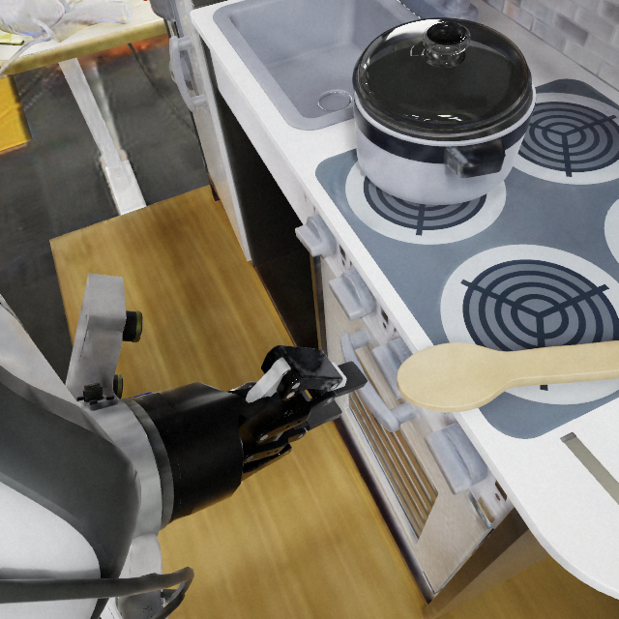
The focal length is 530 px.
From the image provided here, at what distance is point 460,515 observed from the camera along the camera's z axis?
0.41 metres

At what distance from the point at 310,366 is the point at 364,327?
0.15 meters

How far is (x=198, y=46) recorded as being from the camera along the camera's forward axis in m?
0.64

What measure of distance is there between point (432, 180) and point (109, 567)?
0.30 meters

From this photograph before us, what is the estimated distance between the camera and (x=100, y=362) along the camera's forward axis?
0.30 m

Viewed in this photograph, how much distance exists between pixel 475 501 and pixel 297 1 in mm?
550

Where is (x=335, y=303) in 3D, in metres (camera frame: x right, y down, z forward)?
(0.026, -0.006, 0.541)

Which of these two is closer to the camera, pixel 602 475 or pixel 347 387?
pixel 602 475

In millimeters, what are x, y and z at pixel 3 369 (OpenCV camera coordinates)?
(-71, 14, 123)

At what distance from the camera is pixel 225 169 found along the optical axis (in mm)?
783

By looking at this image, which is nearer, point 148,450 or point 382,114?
point 148,450

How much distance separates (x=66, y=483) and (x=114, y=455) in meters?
0.02

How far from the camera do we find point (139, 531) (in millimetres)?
259

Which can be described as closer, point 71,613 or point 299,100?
point 71,613

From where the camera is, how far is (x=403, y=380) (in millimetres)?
292

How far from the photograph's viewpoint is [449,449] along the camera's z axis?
0.33 meters

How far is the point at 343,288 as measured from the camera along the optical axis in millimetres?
409

